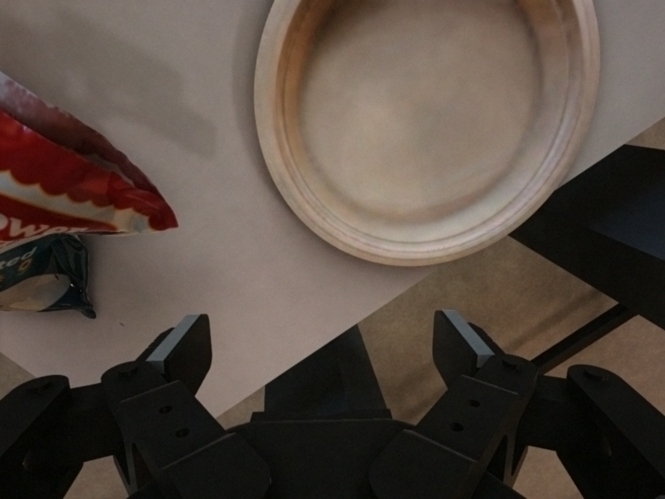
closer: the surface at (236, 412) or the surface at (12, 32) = the surface at (12, 32)
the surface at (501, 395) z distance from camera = 0.08 meters
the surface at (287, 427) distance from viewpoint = 0.08 meters
